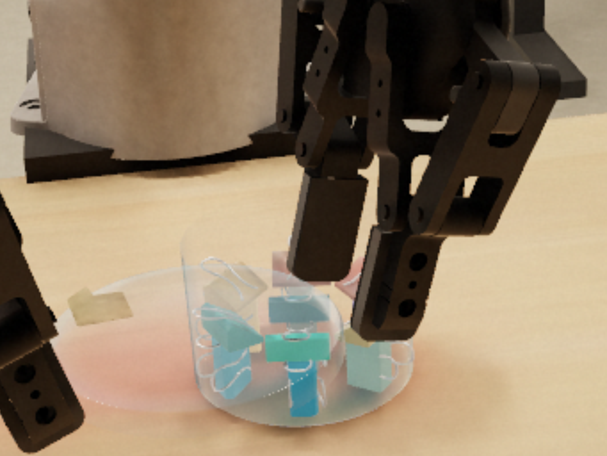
The spot at (63, 309) lies at roughly 745 millimetres from the camera.
The distance from the camera to the spot at (595, 269) is 752 millimetres.
The camera is separated from the spot at (362, 280) by 513 millimetres.
Judging by eye, the spot at (59, 269) is 782 millimetres from the camera.
Of the spot at (502, 107) and the spot at (91, 430), the shallower in depth is the spot at (502, 107).
